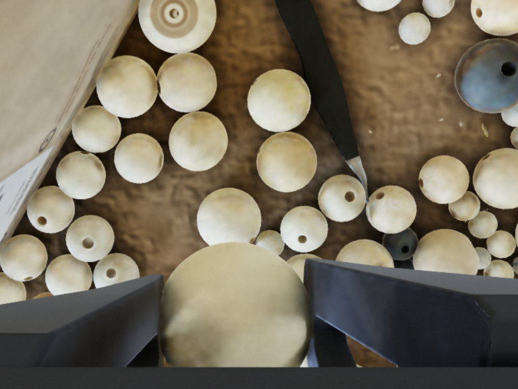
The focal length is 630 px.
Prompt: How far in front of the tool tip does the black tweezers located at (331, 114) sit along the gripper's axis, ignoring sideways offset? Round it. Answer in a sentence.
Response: Only counting the approach direction, the black tweezers located at (331, 114) are forward of the fingertip plane by 13 centimetres.

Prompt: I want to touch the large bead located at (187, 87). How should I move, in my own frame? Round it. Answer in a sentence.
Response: The gripper-frame move from the fingertips to the large bead located at (187, 87) is 1 centimetre left, 3 centimetres up and 12 centimetres forward.

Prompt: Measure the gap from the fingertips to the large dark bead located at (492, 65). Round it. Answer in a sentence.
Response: The distance from the fingertips to the large dark bead located at (492, 65) is 16 centimetres.

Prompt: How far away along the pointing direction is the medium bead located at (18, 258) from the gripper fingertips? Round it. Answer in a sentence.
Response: For the fingertips to be even with the medium bead located at (18, 258), the arm must advance 12 centimetres.

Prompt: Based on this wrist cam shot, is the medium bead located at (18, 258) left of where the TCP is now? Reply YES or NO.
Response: YES

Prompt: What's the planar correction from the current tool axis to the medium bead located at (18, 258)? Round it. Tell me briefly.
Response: Go 9 centimetres left and 5 centimetres down.

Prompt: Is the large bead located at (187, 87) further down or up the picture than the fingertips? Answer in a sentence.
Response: In the picture, the large bead located at (187, 87) appears further up.

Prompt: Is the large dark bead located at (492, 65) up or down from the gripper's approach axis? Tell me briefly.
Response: It's up in the gripper's frame.

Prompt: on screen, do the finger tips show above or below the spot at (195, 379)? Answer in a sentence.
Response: In the image, the finger tips are above the spot at (195, 379).

